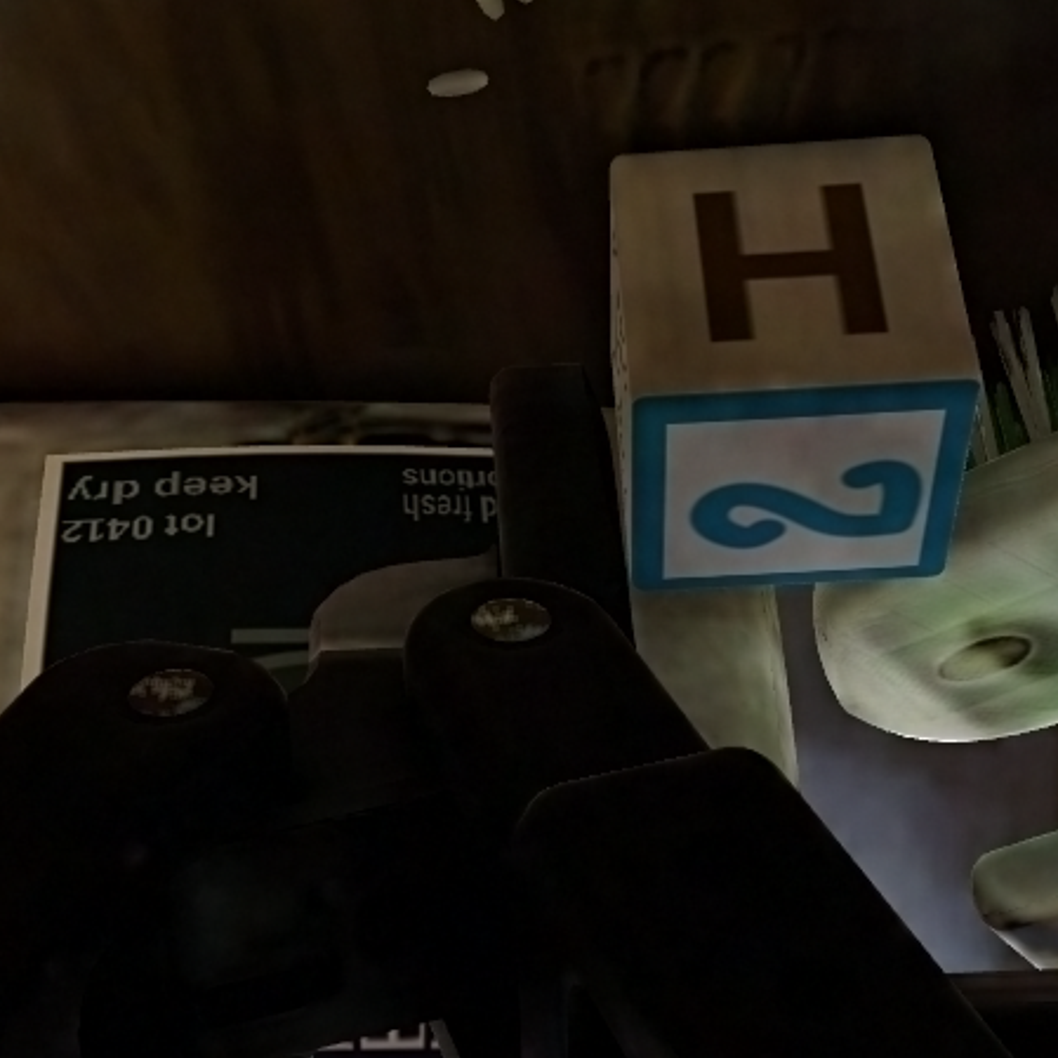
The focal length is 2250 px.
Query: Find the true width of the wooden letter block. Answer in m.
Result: about 0.033 meters
